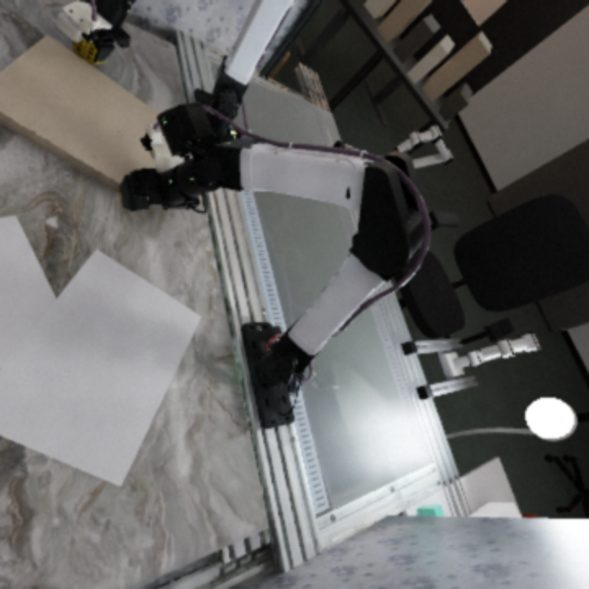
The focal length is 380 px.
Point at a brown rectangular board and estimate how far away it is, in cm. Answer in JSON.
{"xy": [54, 95], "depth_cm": 67.9}
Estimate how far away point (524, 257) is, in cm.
188.5
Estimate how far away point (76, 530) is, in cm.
47.3
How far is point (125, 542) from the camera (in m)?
0.498
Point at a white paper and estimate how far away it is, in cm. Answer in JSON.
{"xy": [107, 354], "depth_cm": 57.7}
